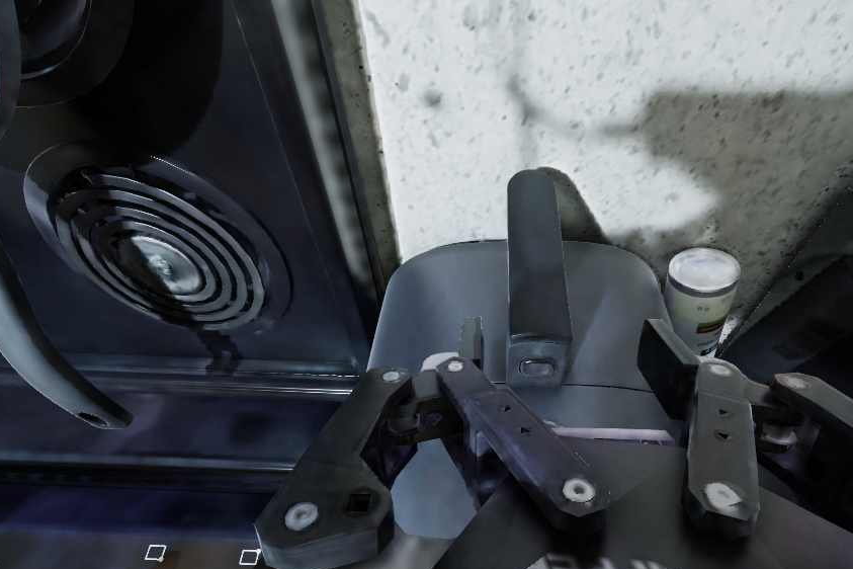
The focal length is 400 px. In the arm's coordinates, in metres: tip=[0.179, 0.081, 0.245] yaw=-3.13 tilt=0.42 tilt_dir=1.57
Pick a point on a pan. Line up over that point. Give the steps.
Pan: pixel (6, 290)
Spot straight below the gripper: (533, 143)
Gap right in the picture ~ -0.305 m
Gap up in the picture ~ -0.026 m
Picture right, in the arm's axes = (cos(yaw), sin(yaw)) = (cos(-3.13), sin(-3.13)) = (-1.000, -0.012)
Picture up, in the arm's axes = (-sin(yaw), cos(yaw)) = (0.012, -1.000)
Move = gap right * picture right + gap up * picture up = -0.305 * (-1.000, -0.012) + (-0.026) * (0.012, -1.000) = (0.305, 0.030) m
Goal = tip + move = (0.179, 0.081) + (0.305, 0.030) = (0.484, 0.111) m
Distance to move = sqrt(0.305**2 + 0.030**2) = 0.306 m
Lined up to begin with (within 0.02 m)? 0.306 >= 0.02, so no
